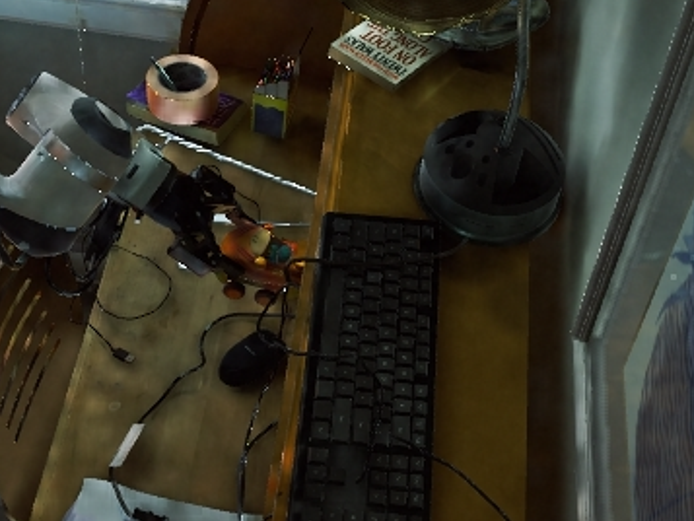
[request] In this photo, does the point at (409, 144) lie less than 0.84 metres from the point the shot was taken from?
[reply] no
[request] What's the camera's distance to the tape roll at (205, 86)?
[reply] 2.02 metres
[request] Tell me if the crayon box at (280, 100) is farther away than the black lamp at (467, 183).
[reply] yes
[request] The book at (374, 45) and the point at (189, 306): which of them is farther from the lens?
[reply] the point at (189, 306)
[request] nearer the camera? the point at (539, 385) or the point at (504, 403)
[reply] the point at (504, 403)
